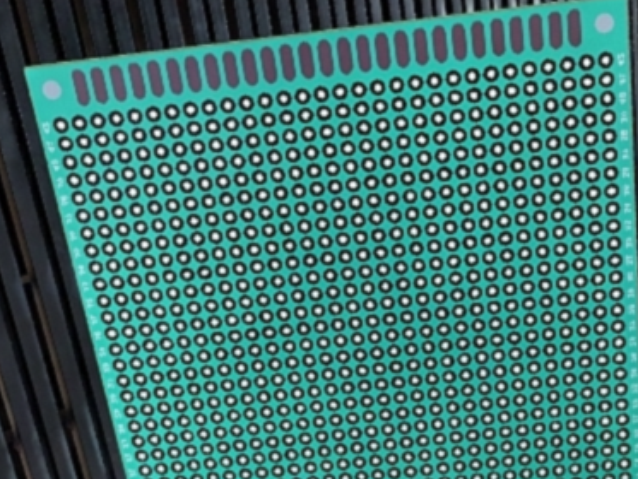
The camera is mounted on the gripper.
distance from camera to pixel (96, 2)? Measure in centimetres.
=> 25.4cm, roughly.
Compute the norm of the vector from pixel (211, 70) to pixel (214, 421). Measure in centimetres.
=> About 5.2cm.
For this image, determine the depth of pixel (214, 421). Measure in centimetres.
=> 13.3cm.
